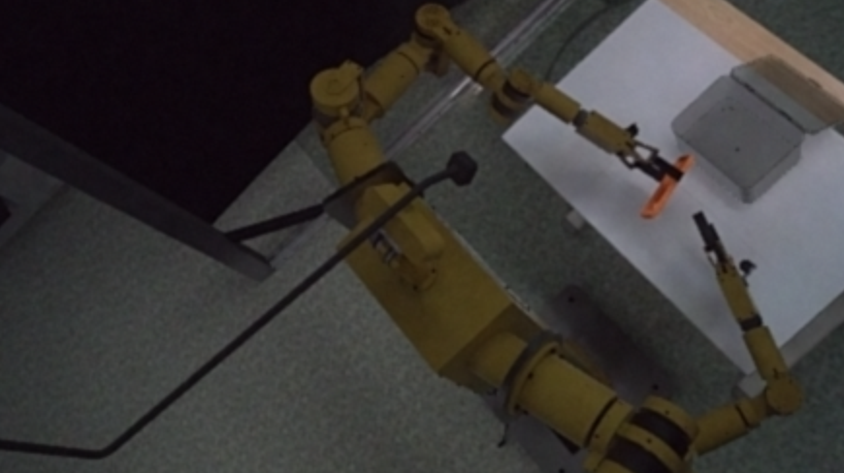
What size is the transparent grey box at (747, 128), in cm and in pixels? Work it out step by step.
Real size ≈ 31.8 cm
Opposite edges: (702, 170), (806, 77)
Size in pixels = √((806 − 702)² + (170 − 77)²) = 140 px
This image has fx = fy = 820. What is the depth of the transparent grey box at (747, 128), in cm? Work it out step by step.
Distance from the camera = focal length × real size ÷ size in pixels = 820 × 31.8 ÷ 140 = 186.3 cm
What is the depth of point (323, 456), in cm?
265.8
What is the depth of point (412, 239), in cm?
120.4
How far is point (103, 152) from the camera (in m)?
2.33
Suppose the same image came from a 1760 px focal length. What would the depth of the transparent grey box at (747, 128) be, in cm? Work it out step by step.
Distance from the camera = focal length × real size ÷ size in pixels = 1760 × 31.8 ÷ 140 = 399.8 cm
